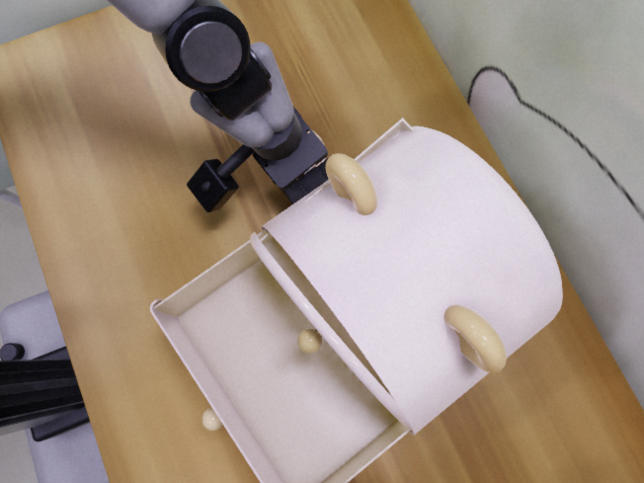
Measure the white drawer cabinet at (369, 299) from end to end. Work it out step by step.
True size ≈ 32.3 cm
Endpoints: (211, 430), (509, 185)
Apparent size = √((509 - 211)² + (430 - 185)²) = 386 px
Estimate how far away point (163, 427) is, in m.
0.574
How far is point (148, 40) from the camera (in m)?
0.689
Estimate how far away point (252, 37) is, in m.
0.694
